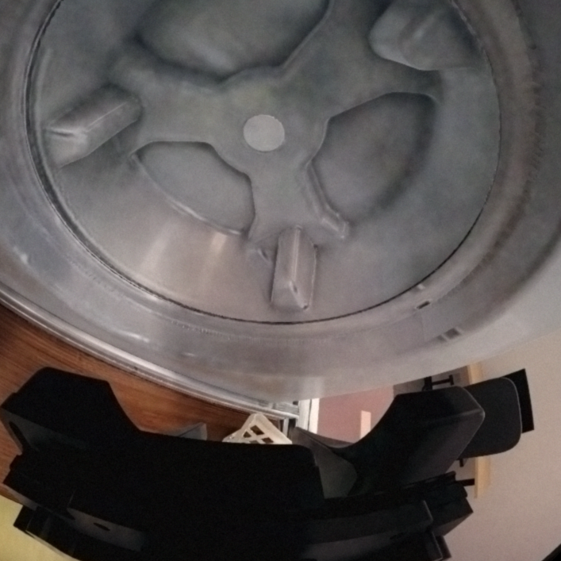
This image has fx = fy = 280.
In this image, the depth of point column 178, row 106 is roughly 140 millimetres.
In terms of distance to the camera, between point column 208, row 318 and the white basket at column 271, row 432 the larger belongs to the white basket at column 271, row 432.
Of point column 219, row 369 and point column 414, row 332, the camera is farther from point column 219, row 369.
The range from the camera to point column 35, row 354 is 176 millimetres.
